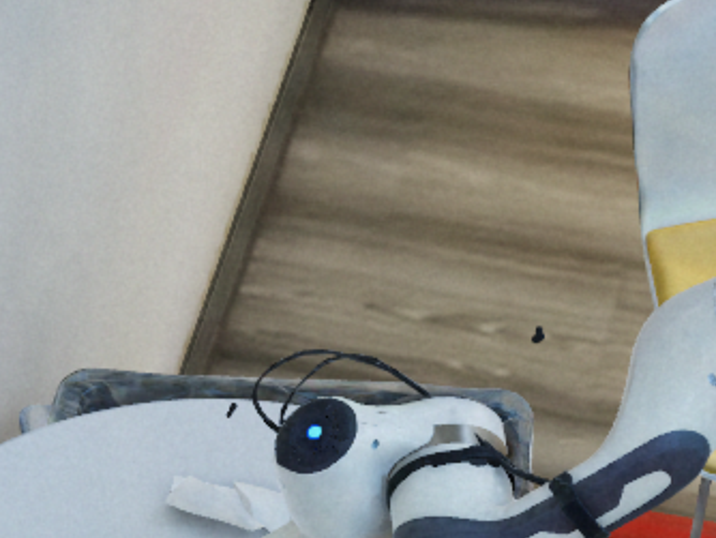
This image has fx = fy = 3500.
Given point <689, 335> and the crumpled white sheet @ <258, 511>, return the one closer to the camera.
point <689, 335>

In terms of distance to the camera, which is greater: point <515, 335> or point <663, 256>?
point <515, 335>

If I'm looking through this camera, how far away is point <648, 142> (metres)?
~3.80 m

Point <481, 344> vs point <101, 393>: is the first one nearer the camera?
no

